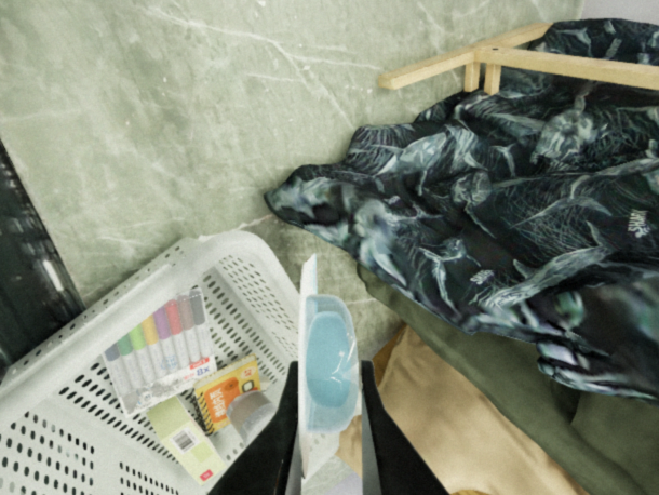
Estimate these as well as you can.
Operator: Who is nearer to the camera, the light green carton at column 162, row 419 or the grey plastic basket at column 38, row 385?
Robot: grey plastic basket
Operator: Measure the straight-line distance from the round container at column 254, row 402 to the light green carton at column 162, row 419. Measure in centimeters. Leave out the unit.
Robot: 10.0
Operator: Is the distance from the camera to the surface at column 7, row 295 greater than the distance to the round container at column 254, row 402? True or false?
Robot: False
